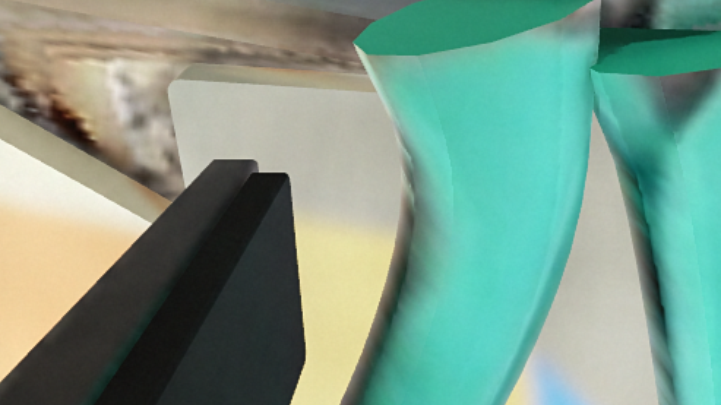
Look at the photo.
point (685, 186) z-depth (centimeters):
6.1
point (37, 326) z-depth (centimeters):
15.9
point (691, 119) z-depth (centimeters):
5.7
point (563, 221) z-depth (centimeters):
6.7
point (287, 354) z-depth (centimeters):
7.7
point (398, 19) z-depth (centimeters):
7.1
